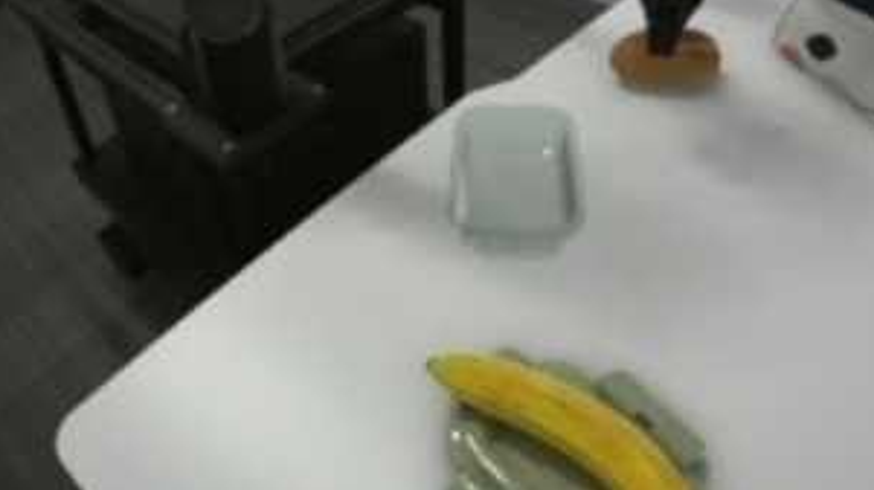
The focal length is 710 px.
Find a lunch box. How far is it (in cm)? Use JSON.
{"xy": [544, 192], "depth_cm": 56.6}
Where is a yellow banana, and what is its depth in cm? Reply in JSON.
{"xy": [492, 387], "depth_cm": 37.7}
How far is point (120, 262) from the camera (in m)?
1.314
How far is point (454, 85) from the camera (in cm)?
132.4
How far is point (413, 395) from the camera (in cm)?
42.5
